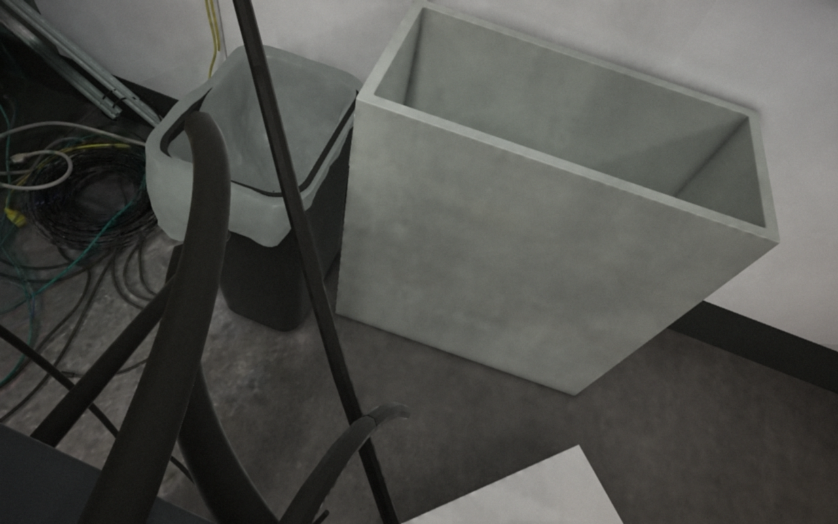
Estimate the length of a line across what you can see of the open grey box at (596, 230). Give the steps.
Real size ≈ 62.2 cm
Opposite edges: (350, 148), (734, 276)
Size in pixels = √((734 - 350)² + (276 - 148)²) = 405 px
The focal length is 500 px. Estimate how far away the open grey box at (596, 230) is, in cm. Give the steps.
Distance from the camera = focal length × real size / size in pixels = 500 × 62.2 / 405 = 76.8 cm
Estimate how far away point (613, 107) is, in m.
0.911
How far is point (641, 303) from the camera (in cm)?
88.5
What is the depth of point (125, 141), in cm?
142.9
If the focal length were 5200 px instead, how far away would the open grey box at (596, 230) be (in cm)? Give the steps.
Distance from the camera = focal length × real size / size in pixels = 5200 × 62.2 / 405 = 798.6 cm
